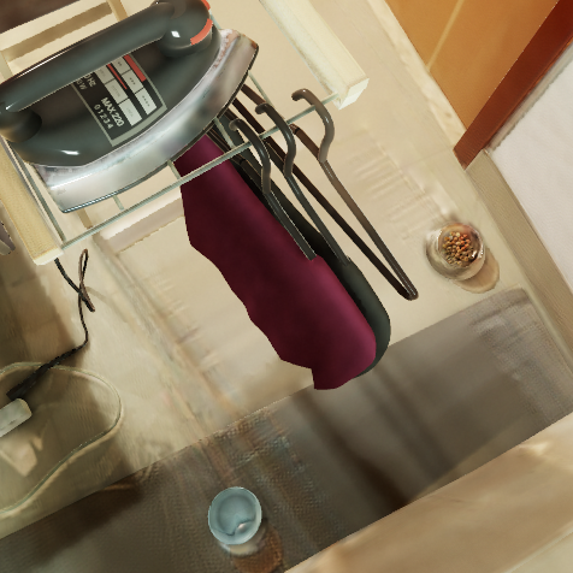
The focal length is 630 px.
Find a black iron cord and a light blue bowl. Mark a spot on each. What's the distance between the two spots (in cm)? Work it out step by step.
Black iron cord: at (25, 385), depth ≈ 131.5 cm
Light blue bowl: at (236, 521), depth ≈ 128.2 cm
Difference in the image plane ≈ 51.8 cm
Depth difference = 131.5 - 128.2 = 3.3 cm
Straight-line distance = √(difference in the image plane² + depth difference²) = √(51.8² + 3.3²) = 51.9 cm
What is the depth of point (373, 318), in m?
0.675
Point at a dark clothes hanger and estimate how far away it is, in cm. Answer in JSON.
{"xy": [336, 183], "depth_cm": 66.9}
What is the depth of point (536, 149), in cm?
128.8
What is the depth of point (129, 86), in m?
0.525
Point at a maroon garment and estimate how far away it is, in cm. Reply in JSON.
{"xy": [336, 336], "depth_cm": 73.2}
